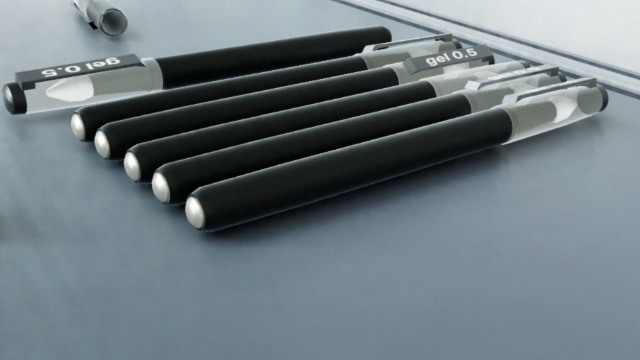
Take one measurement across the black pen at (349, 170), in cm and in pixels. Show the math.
Actual size ≈ 1.1 cm
Edge pixels: (343, 147), (355, 189)
Size in the image = sqrt((355 - 343)^2 + (189 - 147)^2) = 44 px
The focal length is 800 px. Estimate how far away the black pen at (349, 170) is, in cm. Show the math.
Distance = focal length * actual size / size in the image = 800 * 1.1 / 44 = 20.0 cm
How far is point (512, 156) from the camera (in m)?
0.23
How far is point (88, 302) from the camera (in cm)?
15.4
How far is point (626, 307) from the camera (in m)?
0.16
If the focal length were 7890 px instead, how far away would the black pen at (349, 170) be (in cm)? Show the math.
Distance = focal length * actual size / size in the image = 7890 * 1.1 / 44 = 197.2 cm
